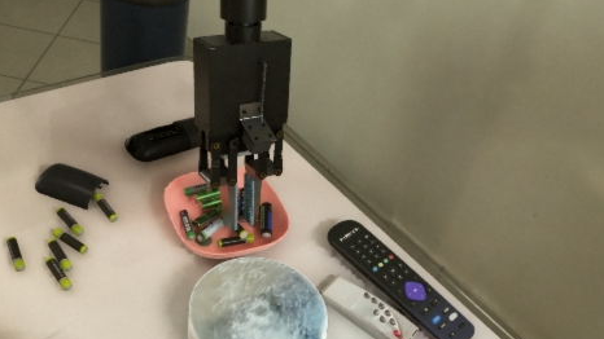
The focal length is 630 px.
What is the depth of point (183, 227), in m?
0.747
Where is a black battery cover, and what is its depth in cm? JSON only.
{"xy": [60, 181], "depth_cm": 74.6}
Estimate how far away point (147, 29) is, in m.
1.083
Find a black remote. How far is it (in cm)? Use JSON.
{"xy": [415, 287], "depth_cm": 71.7}
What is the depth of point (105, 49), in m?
1.138
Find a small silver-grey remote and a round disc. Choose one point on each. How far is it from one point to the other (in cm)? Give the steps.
Small silver-grey remote: at (367, 317), depth ≈ 68.3 cm
Round disc: at (259, 318), depth ≈ 62.7 cm
Offset in the image plane ≈ 11.4 cm
Depth offset = 68.3 - 62.7 = 5.6 cm
Total distance = √(offset in the image plane² + depth offset²) = √(11.4² + 5.6²) = 12.7 cm
